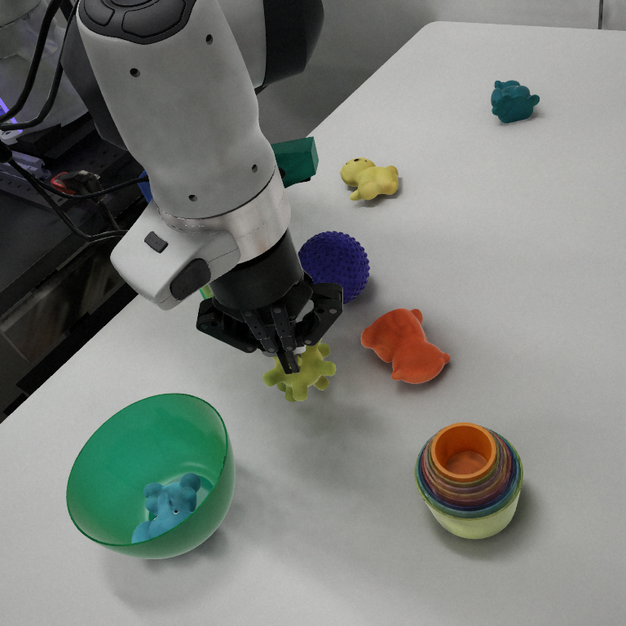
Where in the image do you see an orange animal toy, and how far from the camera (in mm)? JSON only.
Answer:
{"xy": [394, 340], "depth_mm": 661}

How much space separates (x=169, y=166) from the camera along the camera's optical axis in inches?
15.52

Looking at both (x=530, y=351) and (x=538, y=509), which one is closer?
(x=538, y=509)

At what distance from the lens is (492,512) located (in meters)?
0.508

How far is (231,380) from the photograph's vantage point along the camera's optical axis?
73.4 centimetres

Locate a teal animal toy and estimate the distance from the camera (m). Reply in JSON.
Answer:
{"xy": [509, 93], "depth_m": 0.909}

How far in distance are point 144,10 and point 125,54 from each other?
0.081 feet

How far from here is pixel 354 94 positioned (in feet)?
3.618

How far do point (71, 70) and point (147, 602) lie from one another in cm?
44.0

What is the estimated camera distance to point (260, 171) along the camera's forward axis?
425 millimetres

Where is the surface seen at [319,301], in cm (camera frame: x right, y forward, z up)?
(0.5, 53.9, 1.0)

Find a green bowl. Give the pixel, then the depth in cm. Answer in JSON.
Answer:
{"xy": [169, 433], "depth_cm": 65.7}

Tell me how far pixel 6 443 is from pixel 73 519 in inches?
9.85

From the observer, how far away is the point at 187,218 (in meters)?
0.428

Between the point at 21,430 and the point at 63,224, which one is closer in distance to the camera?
the point at 21,430

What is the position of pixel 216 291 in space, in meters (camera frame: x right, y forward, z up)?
(-0.074, 0.502, 0.016)

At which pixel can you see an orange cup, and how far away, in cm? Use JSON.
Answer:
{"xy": [474, 459], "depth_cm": 53.7}

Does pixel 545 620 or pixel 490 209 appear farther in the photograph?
pixel 490 209

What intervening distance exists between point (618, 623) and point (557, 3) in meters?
0.941

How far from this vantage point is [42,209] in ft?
2.868

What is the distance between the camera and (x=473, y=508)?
0.501m
